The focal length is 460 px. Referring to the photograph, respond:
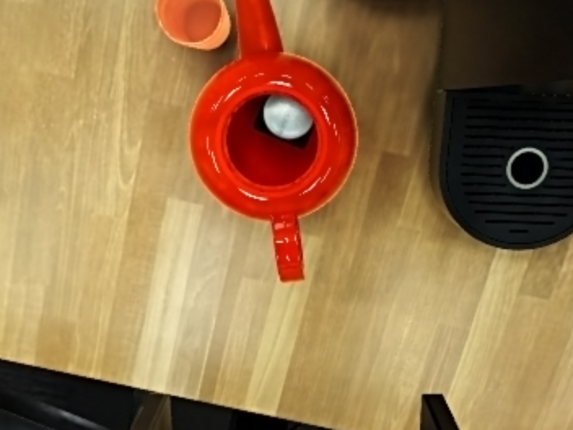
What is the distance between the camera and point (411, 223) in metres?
0.347

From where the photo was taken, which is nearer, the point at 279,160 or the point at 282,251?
the point at 282,251

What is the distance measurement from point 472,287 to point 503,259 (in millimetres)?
32

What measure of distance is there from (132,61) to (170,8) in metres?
0.057

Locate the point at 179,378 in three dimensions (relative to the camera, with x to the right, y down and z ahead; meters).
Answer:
(-0.087, 0.133, 0.382)

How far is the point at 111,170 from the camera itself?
341 millimetres

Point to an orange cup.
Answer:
[176,4]

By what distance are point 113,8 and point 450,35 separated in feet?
0.757

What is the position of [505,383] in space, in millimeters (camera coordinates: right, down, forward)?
(181, 139, 378)

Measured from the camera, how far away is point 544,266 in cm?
35.3

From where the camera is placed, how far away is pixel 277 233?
263mm

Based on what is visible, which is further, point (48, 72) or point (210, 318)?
point (210, 318)

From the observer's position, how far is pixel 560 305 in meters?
0.361

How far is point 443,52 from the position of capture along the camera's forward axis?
0.996ft

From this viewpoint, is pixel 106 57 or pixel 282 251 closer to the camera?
pixel 282 251

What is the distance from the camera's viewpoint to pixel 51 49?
321 millimetres

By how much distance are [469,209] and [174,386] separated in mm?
272

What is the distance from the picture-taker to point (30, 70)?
32.5 centimetres

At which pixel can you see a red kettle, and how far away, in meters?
(248,171), 0.334 meters
